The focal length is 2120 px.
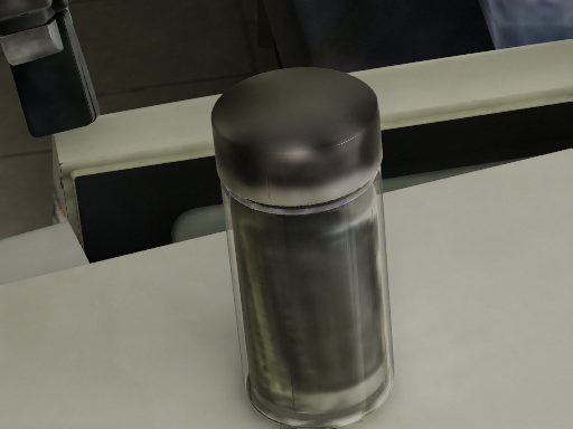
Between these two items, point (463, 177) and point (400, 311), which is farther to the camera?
point (463, 177)

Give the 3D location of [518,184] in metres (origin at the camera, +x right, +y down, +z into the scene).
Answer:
(0.074, -0.010, 0.680)

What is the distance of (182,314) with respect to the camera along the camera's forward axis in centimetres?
63.4

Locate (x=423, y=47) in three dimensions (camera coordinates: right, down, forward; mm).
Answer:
(151, -185, 2344)

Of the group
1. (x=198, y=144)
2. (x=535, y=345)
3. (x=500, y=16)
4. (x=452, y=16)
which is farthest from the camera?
(x=452, y=16)

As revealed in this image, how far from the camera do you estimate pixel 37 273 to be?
2.170 ft

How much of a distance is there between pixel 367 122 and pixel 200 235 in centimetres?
19.8

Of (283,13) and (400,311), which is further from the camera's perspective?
(283,13)

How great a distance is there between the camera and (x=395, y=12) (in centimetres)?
241.2

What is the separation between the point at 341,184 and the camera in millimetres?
540

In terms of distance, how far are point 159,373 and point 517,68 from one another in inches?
7.94

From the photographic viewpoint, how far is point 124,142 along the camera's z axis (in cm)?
71.8

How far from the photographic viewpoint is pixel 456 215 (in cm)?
66.8

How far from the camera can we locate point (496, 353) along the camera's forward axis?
1.993ft

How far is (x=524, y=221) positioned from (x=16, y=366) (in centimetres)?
16.5

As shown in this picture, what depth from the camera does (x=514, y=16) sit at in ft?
7.315

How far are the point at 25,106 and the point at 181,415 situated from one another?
0.140 meters

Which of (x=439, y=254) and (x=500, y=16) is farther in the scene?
(x=500, y=16)

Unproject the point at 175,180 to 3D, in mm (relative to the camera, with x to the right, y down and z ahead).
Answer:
(-38, -12, 717)

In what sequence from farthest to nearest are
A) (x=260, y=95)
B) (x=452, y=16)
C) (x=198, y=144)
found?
(x=452, y=16)
(x=198, y=144)
(x=260, y=95)

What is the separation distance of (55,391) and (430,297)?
0.115 metres

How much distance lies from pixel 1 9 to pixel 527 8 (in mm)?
1612

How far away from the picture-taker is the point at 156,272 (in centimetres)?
65.3
